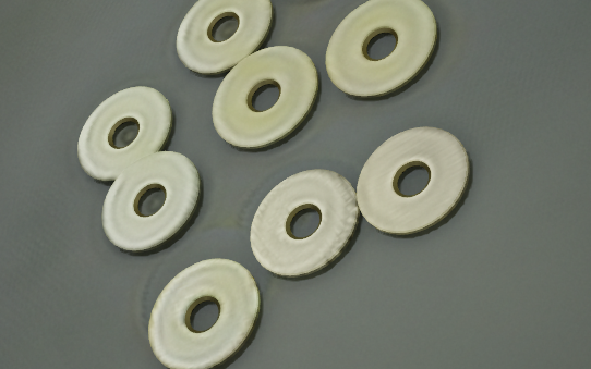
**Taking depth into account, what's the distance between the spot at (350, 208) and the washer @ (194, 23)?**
~9.1 cm

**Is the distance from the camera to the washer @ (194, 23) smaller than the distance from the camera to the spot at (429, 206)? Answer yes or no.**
no

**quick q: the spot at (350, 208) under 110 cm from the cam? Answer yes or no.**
yes

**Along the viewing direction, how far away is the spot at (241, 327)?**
Its depth is about 44.7 cm.

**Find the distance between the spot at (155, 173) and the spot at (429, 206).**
8.7 cm or so.

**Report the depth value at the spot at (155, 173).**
About 48.7 cm from the camera.

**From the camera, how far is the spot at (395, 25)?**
Depth: 47.3 cm.

